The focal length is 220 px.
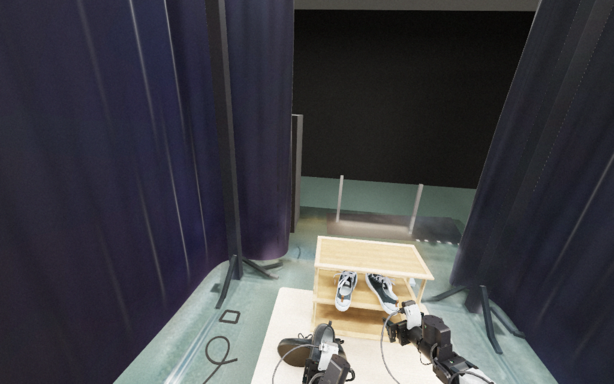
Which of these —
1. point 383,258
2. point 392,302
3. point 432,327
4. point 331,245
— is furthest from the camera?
point 331,245

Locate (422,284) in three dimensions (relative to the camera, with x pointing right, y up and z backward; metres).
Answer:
(0.484, -0.386, -0.926)

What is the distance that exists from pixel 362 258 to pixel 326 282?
9.27 inches

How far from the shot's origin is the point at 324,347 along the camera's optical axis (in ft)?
2.26

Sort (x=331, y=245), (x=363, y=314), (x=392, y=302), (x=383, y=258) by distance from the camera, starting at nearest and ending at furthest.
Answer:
(x=392, y=302) < (x=383, y=258) < (x=331, y=245) < (x=363, y=314)

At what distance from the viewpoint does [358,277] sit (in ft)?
3.64

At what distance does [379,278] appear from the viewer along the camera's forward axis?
3.290ft

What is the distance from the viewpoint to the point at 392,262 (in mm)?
941

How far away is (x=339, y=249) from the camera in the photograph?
1.01 metres

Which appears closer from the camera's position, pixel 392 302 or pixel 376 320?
pixel 392 302

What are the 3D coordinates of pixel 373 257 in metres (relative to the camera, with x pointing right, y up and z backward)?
(0.294, -0.286, -0.970)

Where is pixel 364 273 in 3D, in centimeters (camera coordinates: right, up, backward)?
(29.4, -42.0, -113.2)

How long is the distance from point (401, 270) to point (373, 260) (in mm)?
114

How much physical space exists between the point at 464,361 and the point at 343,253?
50.3cm

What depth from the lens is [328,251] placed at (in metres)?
1.00

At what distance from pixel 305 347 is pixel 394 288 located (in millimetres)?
482

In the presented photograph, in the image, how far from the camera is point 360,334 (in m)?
1.01

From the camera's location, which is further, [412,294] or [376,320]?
[376,320]

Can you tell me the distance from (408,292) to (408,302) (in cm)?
31.6

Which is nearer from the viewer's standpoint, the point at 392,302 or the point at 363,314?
the point at 392,302

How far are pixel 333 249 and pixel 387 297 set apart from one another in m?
0.28

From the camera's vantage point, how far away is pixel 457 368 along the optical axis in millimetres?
582

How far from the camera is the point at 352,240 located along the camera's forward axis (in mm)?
1086
